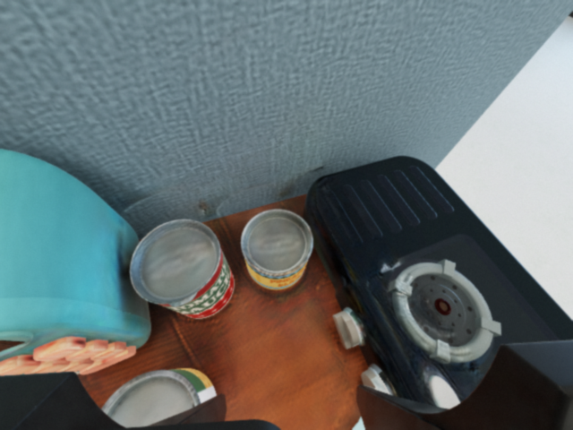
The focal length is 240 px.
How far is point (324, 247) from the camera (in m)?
0.242
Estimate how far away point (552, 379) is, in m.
0.039
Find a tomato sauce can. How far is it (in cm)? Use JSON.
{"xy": [193, 270], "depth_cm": 17.7}
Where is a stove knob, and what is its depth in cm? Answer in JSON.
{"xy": [347, 330], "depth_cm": 20.3}
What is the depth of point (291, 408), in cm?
19.6
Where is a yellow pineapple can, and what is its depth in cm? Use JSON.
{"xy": [283, 234], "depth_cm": 22.7}
